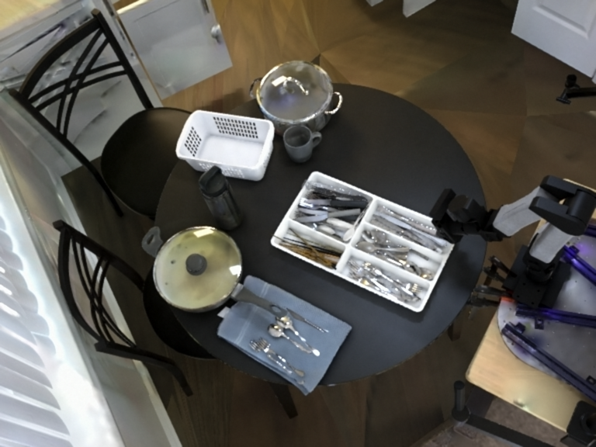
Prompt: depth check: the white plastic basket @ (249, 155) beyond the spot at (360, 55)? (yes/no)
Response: No

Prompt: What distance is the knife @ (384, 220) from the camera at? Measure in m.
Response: 1.98 meters

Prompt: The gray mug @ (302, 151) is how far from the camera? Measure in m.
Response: 2.05 meters

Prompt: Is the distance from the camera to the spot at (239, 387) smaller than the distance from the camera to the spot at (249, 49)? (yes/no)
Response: Yes

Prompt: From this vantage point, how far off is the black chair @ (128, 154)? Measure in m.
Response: 2.58 meters

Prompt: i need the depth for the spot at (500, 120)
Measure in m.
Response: 2.97 meters

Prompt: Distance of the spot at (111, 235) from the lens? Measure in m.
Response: 2.96 meters

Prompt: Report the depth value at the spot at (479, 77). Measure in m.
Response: 3.10 meters

